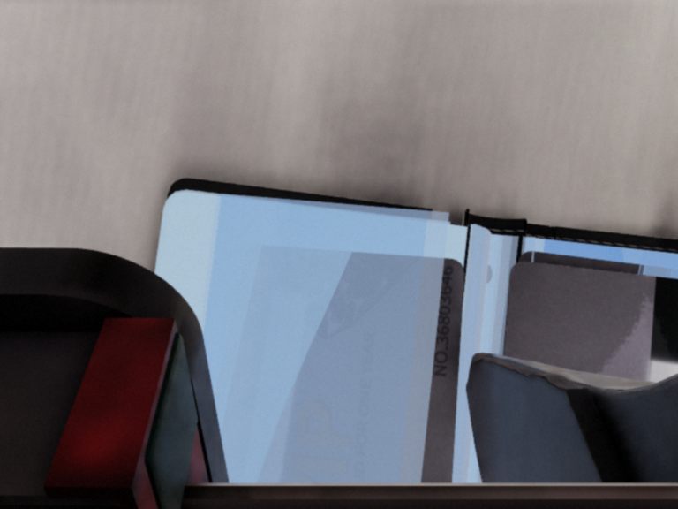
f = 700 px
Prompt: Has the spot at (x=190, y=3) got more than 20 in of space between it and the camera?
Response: No.

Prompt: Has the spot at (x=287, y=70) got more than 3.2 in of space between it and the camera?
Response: Yes.

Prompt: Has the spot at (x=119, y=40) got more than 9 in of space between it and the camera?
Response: No.

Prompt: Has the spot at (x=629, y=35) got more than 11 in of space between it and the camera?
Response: No.

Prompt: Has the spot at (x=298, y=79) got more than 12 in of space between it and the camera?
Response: No.

